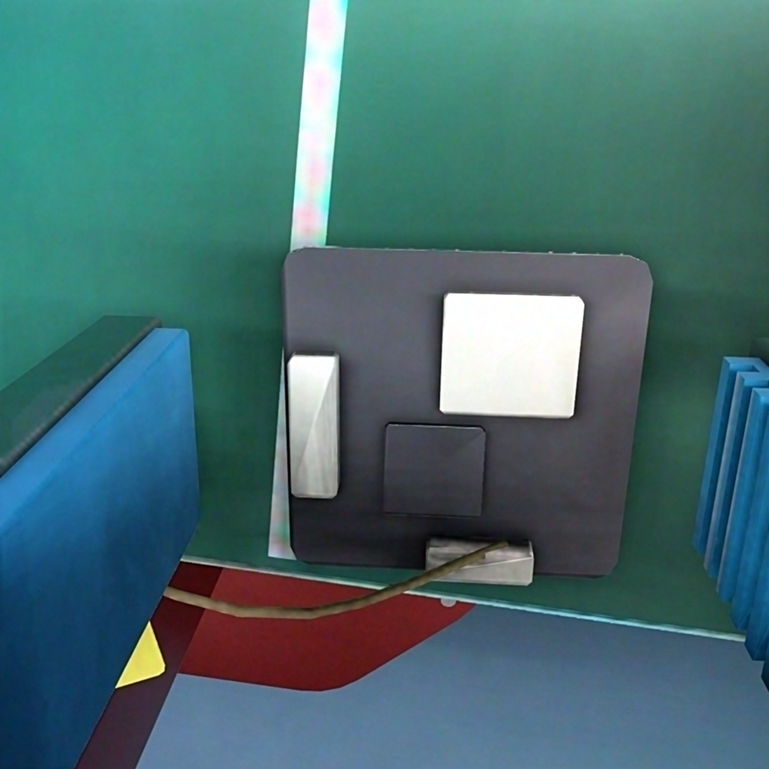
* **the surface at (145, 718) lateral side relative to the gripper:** Left.
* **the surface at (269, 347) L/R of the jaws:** Left.
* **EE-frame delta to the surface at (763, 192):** 4 cm right, then 2 cm up, then 3 cm forward.
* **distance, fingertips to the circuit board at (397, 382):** 1 cm.
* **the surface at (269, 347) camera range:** 12 cm.
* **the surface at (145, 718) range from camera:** 41 cm.
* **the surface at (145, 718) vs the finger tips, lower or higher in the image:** Lower.
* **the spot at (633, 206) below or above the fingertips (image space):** Above.
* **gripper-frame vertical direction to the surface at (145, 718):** Down.
